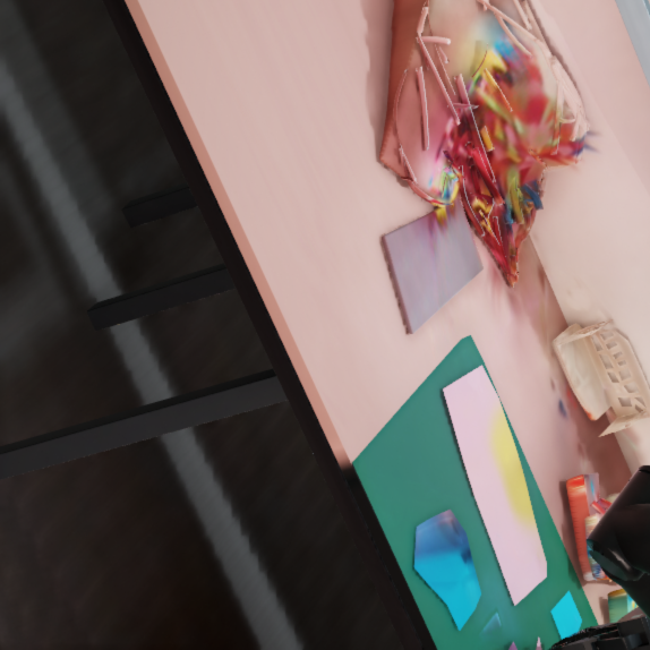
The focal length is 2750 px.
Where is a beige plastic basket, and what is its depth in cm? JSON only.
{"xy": [599, 390], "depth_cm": 388.9}
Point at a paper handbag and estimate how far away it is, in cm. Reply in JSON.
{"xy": [582, 501], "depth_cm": 373.2}
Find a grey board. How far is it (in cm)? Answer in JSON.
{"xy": [437, 241], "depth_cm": 360.6}
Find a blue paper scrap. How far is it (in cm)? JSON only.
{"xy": [567, 609], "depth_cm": 367.1}
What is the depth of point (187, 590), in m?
4.236
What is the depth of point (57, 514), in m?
4.009
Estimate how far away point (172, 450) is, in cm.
429.7
